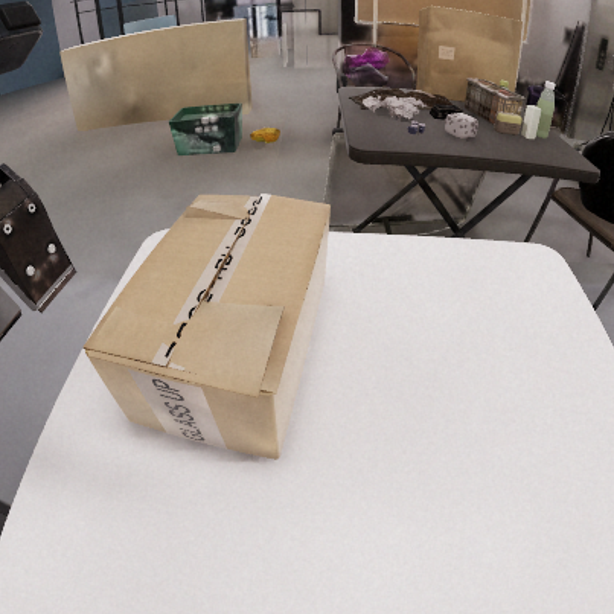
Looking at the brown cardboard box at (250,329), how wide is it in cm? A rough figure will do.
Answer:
16 cm
